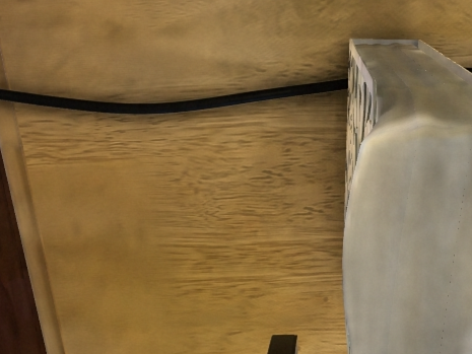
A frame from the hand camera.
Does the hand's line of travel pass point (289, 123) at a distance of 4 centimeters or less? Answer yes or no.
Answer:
no
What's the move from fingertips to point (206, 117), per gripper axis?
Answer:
I'd say 10.4 centimeters left, 6.5 centimeters up and 19.1 centimeters forward.
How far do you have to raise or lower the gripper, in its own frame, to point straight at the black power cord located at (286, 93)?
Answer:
The up/down move of the end effector in its own frame that lines it up with the black power cord located at (286, 93) is 7.9 centimeters up.
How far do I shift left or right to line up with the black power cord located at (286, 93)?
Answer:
5.4 centimeters left or so.
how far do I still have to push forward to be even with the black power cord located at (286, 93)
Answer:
18.2 centimeters ahead.
